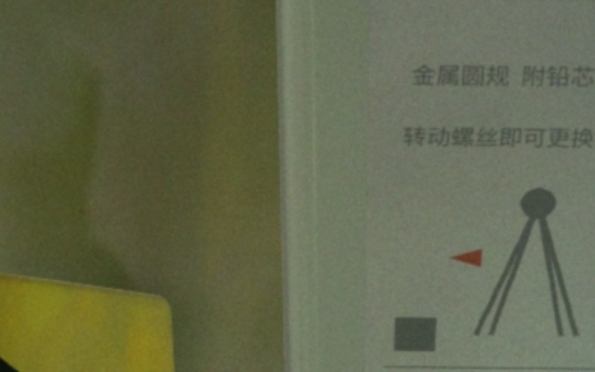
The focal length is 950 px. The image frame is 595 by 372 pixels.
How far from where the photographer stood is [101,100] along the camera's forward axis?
99 mm

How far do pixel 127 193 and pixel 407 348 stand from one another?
0.116 feet

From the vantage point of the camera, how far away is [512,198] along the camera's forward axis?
0.266ft

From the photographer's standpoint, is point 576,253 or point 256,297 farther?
point 256,297

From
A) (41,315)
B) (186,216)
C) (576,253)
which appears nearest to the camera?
(41,315)

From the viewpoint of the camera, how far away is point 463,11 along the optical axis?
0.074 m

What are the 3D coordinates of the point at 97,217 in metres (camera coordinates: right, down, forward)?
(-0.022, 0.003, 0.106)

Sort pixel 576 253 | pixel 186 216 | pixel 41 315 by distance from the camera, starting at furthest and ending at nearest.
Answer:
pixel 186 216 → pixel 576 253 → pixel 41 315

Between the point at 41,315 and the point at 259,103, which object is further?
the point at 259,103

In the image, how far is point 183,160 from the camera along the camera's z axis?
10.2cm

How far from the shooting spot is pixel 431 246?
8.4cm

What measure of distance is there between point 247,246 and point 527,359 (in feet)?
0.110

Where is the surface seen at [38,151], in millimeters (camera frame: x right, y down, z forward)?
(-27, -4, 102)

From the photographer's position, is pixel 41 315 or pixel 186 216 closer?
pixel 41 315

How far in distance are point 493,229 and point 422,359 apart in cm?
1.5

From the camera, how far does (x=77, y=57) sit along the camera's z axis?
0.320ft

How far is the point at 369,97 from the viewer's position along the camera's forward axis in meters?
0.078

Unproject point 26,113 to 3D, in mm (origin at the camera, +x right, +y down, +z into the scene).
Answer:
(-28, -8, 101)

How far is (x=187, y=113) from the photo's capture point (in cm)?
9.9

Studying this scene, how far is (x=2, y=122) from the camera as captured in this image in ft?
0.332

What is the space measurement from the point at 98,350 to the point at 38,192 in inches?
1.41

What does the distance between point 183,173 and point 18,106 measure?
0.060ft
